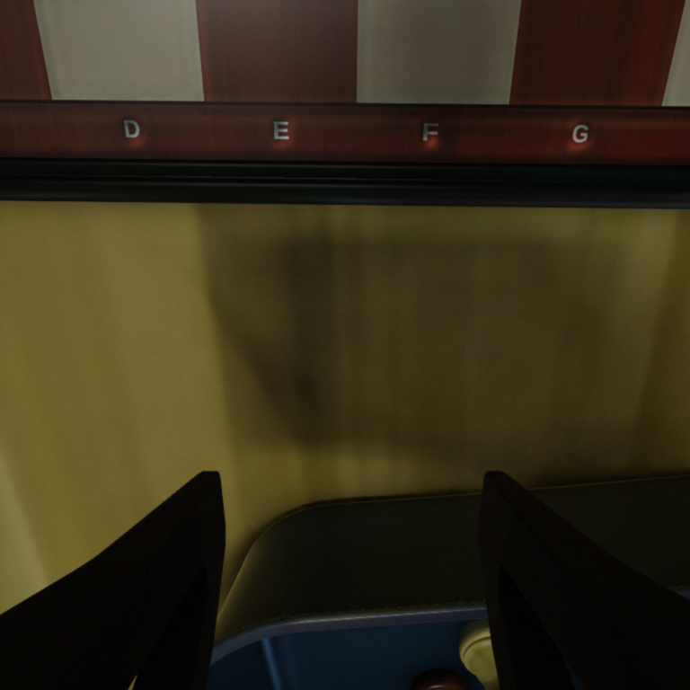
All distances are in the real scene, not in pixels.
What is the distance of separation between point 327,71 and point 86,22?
53mm

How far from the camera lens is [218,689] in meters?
0.237

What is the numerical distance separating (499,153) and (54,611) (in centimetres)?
13.6

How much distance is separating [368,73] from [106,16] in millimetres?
58

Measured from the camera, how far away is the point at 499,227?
0.642 ft

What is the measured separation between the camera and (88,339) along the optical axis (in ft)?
0.704

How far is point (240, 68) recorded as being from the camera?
0.152 metres

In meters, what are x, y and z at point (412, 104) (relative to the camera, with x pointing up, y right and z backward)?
(0.055, 0.016, -0.156)

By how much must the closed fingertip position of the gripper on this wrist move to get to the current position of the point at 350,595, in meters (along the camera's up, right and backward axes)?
(-0.048, 0.001, -0.089)

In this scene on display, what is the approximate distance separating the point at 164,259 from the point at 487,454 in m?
0.125

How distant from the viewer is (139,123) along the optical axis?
15.8 cm

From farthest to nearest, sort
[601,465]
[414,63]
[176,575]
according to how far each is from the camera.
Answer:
[601,465]
[414,63]
[176,575]

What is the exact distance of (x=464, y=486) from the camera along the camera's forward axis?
242 mm

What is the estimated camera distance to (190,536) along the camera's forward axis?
8.7cm

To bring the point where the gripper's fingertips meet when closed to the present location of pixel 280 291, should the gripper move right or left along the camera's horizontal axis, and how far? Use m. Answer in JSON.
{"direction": "left", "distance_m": 0.021}

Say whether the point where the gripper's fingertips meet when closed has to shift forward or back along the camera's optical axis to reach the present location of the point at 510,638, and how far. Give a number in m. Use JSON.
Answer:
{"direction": "back", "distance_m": 0.017}

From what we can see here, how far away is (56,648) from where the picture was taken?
57 millimetres

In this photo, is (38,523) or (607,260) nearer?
(607,260)

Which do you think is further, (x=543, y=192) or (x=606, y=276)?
(x=606, y=276)

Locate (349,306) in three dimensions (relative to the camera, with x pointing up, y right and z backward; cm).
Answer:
(1.2, 0.2, -20.8)

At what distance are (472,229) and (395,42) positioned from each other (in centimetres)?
6.3

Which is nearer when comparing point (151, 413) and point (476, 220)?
point (476, 220)

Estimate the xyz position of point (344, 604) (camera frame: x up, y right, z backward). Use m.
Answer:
(-0.075, 0.000, -0.196)

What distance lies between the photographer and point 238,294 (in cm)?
20.7

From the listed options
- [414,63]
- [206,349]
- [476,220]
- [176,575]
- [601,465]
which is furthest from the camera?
[601,465]

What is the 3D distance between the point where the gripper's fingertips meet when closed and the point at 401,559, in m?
0.110
